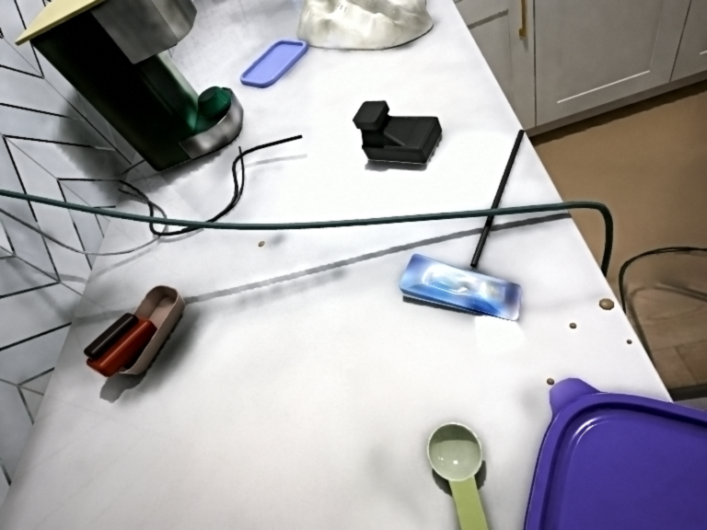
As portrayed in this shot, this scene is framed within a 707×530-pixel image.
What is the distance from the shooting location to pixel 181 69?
1.010 m

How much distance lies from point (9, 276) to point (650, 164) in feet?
5.937

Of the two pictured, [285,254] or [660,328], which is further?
[660,328]

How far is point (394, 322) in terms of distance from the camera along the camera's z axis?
42.1 cm

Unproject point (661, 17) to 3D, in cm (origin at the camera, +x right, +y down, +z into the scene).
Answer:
(96.9, -77.8, 131.8)

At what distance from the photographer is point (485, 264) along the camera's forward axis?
1.384ft

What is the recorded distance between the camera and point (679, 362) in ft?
3.676

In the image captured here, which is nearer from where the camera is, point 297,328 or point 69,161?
point 297,328

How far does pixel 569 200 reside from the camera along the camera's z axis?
1520mm

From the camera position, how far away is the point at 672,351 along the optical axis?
114.1 cm

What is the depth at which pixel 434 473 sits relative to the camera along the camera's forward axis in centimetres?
33.2

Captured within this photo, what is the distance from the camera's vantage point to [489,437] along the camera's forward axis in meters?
0.333

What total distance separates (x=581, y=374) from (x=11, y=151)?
75.1cm

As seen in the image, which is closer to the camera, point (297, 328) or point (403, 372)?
point (403, 372)

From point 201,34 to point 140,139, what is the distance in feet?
1.861

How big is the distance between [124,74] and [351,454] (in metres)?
0.609

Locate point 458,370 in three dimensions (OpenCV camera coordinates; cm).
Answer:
(9.3, 9.3, 37.1)
